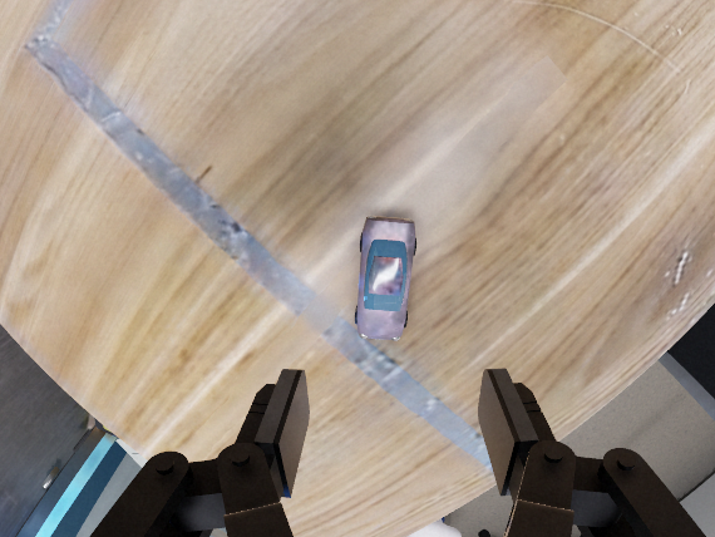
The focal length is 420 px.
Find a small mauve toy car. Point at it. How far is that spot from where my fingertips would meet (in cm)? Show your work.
Where the fingertips would meet: at (394, 396), depth ≈ 13.2 cm
Small mauve toy car: at (390, 308), depth ≈ 22.4 cm
Ahead = object depth - fingertip depth = 22.4 - 13.2 = 9.2 cm
Right of the fingertips ≈ 0.0 cm
Down from the fingertips ≈ -2.2 cm
Distance = √(ahead² + right² + down²) = √(9.2² + 0.0² + (-2.2)²) = 9.5 cm
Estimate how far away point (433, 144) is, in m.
0.207
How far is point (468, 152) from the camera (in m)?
0.208
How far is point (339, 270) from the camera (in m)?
0.232
